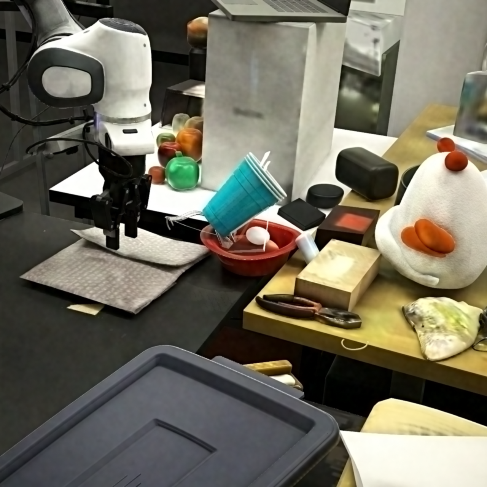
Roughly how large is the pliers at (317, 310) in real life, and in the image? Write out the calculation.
Real size: about 16.1 cm
Edges: (255, 298), (361, 320)
Size in the image = sqrt((361 - 255)^2 + (320 - 298)^2) = 108 px
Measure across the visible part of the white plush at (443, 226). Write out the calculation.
Real size: about 19.0 cm
Edges: (406, 277), (482, 176)
Size in the image = sqrt((482 - 406)^2 + (277 - 176)^2) = 126 px
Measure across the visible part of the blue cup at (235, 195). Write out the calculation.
Real size: about 13.3 cm
Edges: (204, 216), (270, 173)
Size in the image = sqrt((270 - 204)^2 + (216 - 173)^2) = 79 px
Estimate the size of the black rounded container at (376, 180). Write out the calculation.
Real size: about 13.9 cm
Edges: (336, 158), (396, 189)
Size in the image = sqrt((396 - 336)^2 + (189 - 158)^2) = 68 px
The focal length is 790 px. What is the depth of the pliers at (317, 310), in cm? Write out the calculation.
Depth = focal length * real size / size in the image = 790 * 16.1 / 108 = 117.8 cm
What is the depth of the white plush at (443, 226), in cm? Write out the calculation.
Depth = focal length * real size / size in the image = 790 * 19.0 / 126 = 119.1 cm
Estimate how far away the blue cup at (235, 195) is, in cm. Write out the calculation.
Depth = focal length * real size / size in the image = 790 * 13.3 / 79 = 133.0 cm
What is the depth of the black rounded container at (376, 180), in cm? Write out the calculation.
Depth = focal length * real size / size in the image = 790 * 13.9 / 68 = 161.5 cm
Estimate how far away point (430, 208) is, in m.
1.18
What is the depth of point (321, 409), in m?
0.87
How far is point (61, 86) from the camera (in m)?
1.13
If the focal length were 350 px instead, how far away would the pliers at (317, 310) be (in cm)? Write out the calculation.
Depth = focal length * real size / size in the image = 350 * 16.1 / 108 = 52.2 cm
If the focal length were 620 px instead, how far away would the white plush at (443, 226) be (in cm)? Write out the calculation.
Depth = focal length * real size / size in the image = 620 * 19.0 / 126 = 93.5 cm
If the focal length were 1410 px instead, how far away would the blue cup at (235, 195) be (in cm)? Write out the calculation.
Depth = focal length * real size / size in the image = 1410 * 13.3 / 79 = 237.4 cm
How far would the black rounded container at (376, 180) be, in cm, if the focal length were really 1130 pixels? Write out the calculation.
Depth = focal length * real size / size in the image = 1130 * 13.9 / 68 = 231.0 cm
